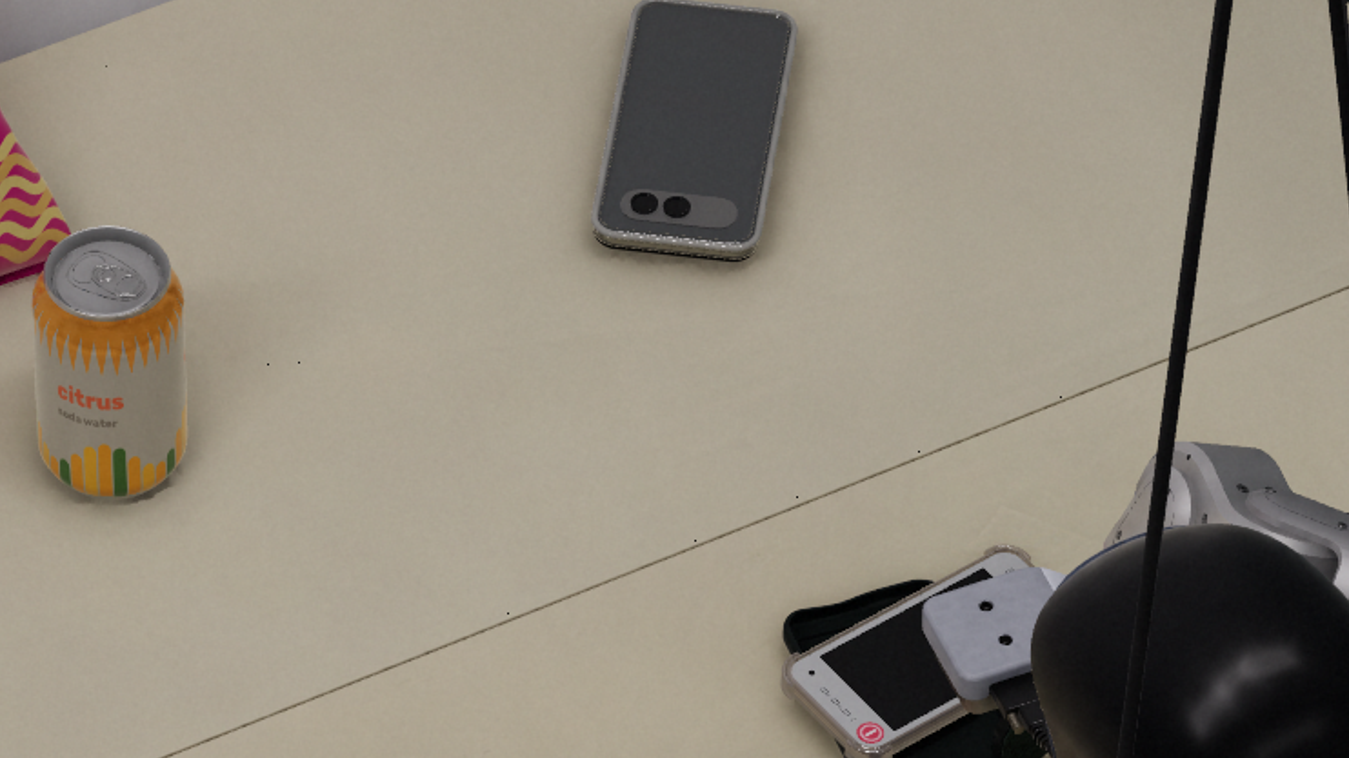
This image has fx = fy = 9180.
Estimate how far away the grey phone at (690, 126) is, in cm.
410.4
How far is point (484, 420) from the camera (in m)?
3.997
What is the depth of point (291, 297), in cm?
404.6
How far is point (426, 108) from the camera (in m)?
4.127
